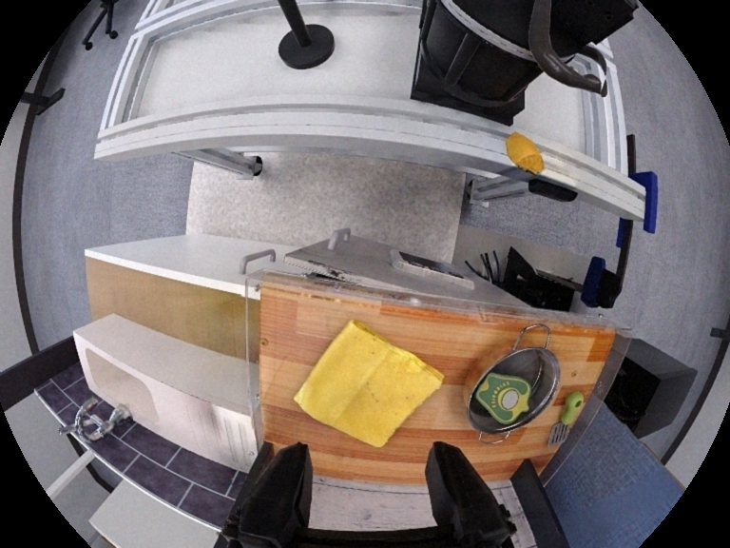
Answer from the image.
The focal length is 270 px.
The yellow towel at <372, 367> vs point <255, 217>: is the first one farther from the camera?
(A) No
(B) Yes
A
Say which is more distant from the camera: point <200, 156> or point <196, 32>.
(A) point <196, 32>
(B) point <200, 156>
B
I'm checking: point <442, 219> further than 11 in from the camera?
(A) Yes
(B) No
A
farther from camera: the silver metal pot at <540, 371> or point <183, 325>?
(A) point <183, 325>
(B) the silver metal pot at <540, 371>
A
Camera-to-spatula at <574, 401> range?
(A) 15.7 in
(B) 53.7 in
(C) 8.5 in
(D) 29.1 in
C
Tell me the distance from the camera to point <380, 133>.
(A) 14.6 in
(B) 7.5 in
B
Compute the norm of the vector from the silver metal pot at <540, 371> to point <200, 156>.
(A) 11.7 in
(B) 24.3 in
(C) 5.7 in
(D) 50.3 in
B
